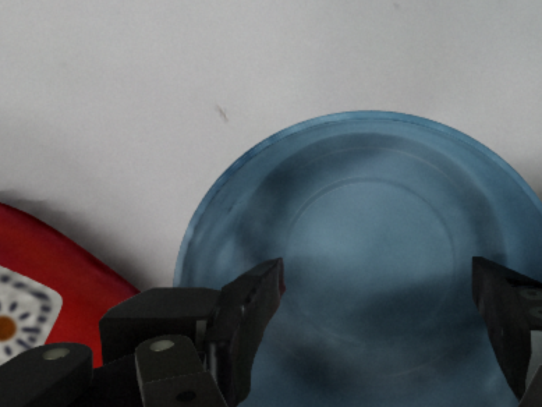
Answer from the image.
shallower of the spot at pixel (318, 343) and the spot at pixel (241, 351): the spot at pixel (241, 351)
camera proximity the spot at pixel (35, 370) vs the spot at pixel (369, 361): the spot at pixel (35, 370)
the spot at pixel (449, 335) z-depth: 20.0 centimeters
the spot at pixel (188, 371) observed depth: 9.8 centimeters
